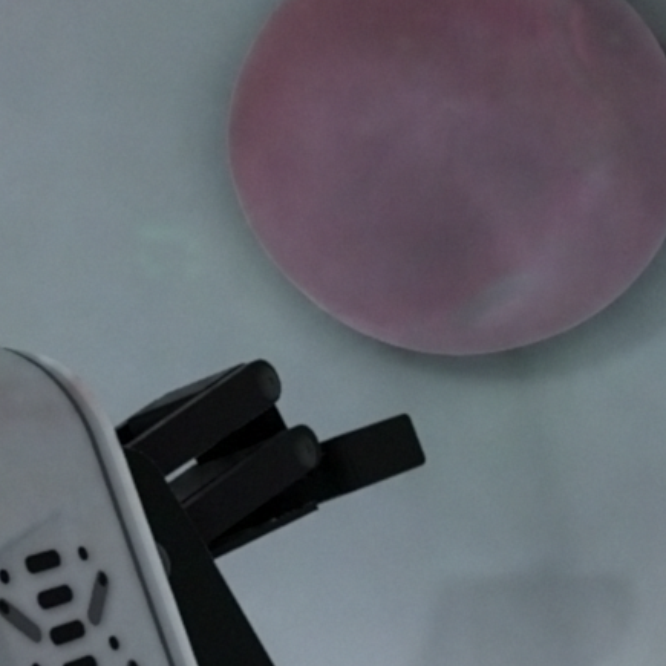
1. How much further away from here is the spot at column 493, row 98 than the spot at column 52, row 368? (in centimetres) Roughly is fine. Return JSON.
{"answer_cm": 25}
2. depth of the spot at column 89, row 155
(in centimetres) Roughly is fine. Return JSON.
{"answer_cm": 61}
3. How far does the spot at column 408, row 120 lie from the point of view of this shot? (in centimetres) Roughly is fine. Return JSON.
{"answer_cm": 56}
